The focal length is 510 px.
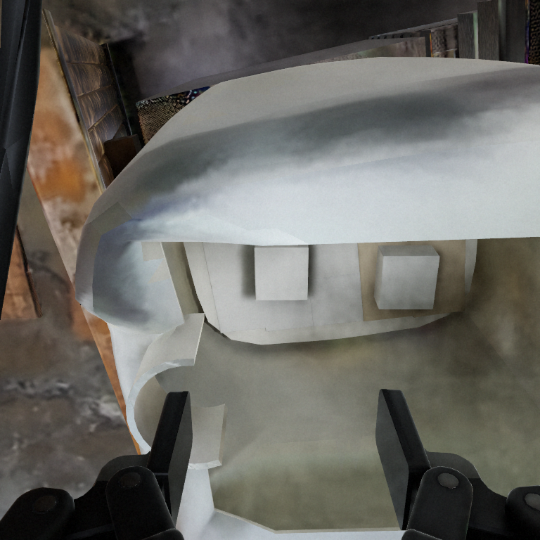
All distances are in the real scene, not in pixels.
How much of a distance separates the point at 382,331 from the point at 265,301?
11.4 centimetres

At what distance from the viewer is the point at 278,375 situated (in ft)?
1.509

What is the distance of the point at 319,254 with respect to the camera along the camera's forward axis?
449 mm

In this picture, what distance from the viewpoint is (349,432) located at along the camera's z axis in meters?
0.386

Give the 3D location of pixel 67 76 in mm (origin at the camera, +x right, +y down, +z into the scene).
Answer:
(-158, -151, 402)

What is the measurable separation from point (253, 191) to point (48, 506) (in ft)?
0.385

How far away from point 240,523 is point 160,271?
0.145 meters

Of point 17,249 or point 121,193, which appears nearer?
point 121,193

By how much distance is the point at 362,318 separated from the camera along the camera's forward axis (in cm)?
47.4

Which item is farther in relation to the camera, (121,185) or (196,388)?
(196,388)

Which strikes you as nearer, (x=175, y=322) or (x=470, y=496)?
(x=470, y=496)

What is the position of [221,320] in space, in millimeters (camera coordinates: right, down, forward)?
(-45, 47, 477)

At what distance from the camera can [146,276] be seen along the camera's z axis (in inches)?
8.57

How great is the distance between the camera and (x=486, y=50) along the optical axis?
438mm

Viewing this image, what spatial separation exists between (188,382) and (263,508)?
11.4cm

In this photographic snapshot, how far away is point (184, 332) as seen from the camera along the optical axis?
0.802 feet

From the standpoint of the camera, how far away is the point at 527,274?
387 millimetres
